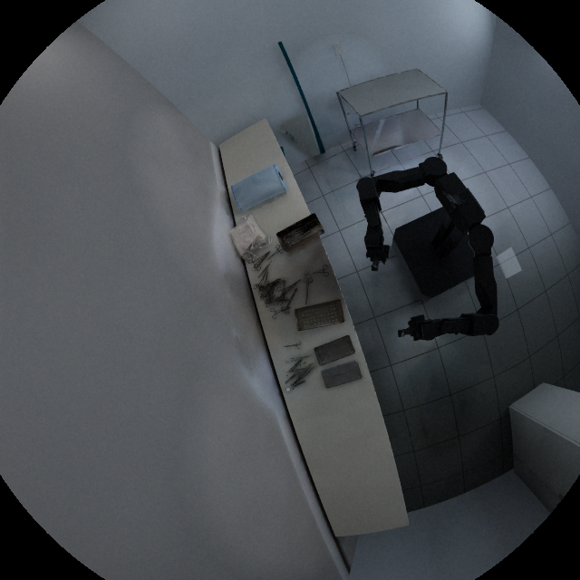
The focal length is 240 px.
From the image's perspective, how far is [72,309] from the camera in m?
0.42

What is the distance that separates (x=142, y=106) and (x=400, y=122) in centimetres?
213.5

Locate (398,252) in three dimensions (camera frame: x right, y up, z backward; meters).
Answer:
(0.857, 0.298, -1.727)

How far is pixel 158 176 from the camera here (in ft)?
3.10

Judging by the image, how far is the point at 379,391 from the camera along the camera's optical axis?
5.732ft

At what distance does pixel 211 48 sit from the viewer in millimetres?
956

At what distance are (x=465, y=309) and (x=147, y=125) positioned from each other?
260.1 centimetres

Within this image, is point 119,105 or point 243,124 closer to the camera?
point 119,105

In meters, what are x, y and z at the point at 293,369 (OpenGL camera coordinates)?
(0.017, -0.436, -1.253)

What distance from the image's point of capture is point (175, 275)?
87.4 cm

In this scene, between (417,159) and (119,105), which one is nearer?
(119,105)

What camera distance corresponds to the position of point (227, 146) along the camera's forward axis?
5.909ft

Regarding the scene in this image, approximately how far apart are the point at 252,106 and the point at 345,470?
2.71 m

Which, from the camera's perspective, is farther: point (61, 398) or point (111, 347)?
point (111, 347)

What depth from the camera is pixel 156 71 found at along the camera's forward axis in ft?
3.14

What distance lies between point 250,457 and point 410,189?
2395mm

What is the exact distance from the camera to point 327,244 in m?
2.13
